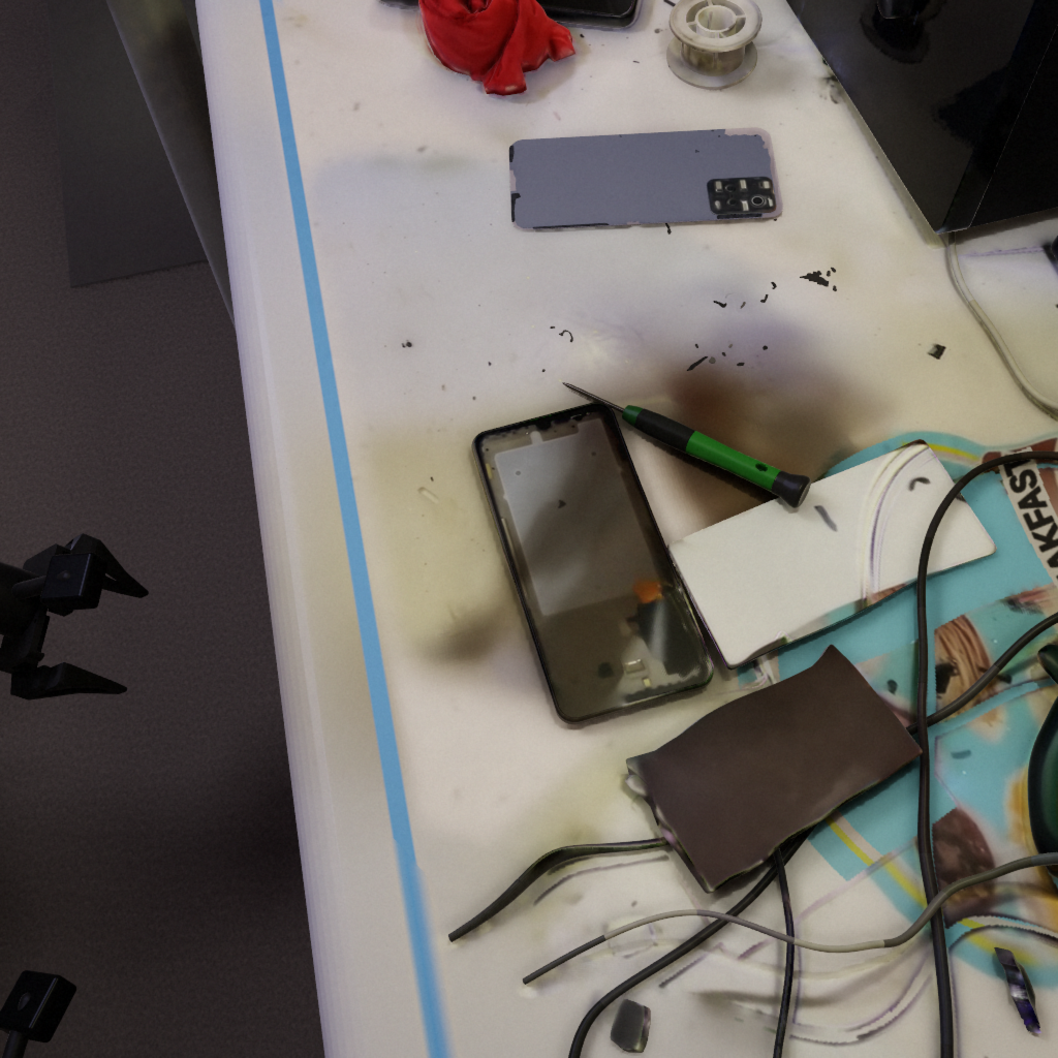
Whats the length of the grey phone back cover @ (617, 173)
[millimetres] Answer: 160 mm
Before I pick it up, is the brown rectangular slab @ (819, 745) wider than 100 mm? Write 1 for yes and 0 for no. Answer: 0
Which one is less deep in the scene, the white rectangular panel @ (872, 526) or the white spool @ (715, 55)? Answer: the white rectangular panel
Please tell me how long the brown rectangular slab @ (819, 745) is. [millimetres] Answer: 121 mm
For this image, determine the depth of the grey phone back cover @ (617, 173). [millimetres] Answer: 717 mm
